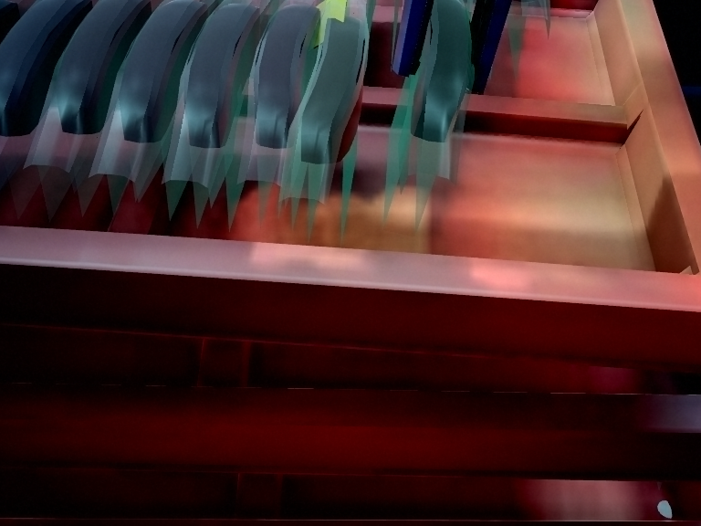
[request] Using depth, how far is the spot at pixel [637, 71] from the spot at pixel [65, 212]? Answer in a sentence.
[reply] It comes to 9.8 inches.
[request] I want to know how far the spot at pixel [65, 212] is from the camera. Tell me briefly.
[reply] Around 14.8 inches.
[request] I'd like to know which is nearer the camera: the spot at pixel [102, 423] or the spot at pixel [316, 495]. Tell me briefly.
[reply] The spot at pixel [102, 423], I think.
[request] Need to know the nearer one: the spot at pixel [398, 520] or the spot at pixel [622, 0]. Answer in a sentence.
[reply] I'd say the spot at pixel [398, 520].
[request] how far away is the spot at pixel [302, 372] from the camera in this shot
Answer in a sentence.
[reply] That's 16.3 inches.
